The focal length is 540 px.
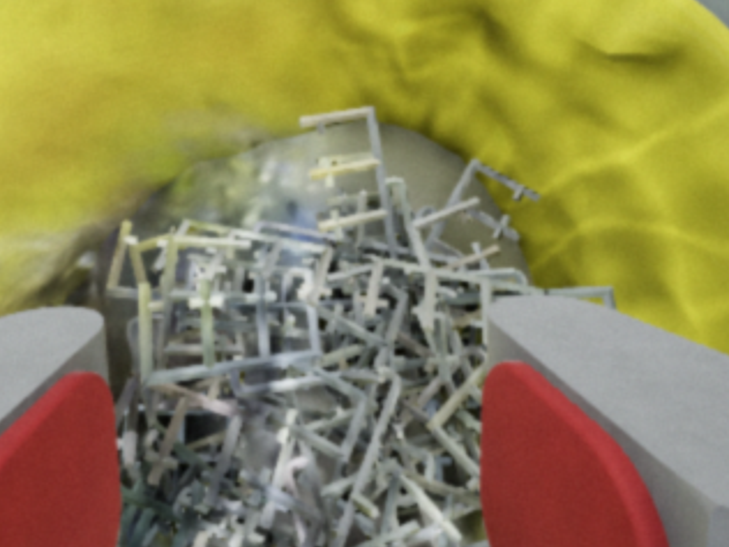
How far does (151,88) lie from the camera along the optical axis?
22.4cm

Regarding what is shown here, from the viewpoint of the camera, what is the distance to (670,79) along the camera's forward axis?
0.625 ft

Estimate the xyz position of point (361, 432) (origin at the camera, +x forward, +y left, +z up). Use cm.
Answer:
(22.4, 0.5, -5.7)

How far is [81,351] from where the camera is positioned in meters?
0.070

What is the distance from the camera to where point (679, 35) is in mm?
180

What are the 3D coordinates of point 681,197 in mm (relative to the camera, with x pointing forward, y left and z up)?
(199, -105, 29)

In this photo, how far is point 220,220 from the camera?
0.856ft

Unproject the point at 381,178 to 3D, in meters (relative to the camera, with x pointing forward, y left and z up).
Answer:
(0.221, -0.005, 0.041)

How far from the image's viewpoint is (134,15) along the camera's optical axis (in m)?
0.189

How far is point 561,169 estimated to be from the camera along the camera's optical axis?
0.827ft

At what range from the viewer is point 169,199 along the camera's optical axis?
273 mm

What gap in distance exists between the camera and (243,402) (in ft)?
0.774
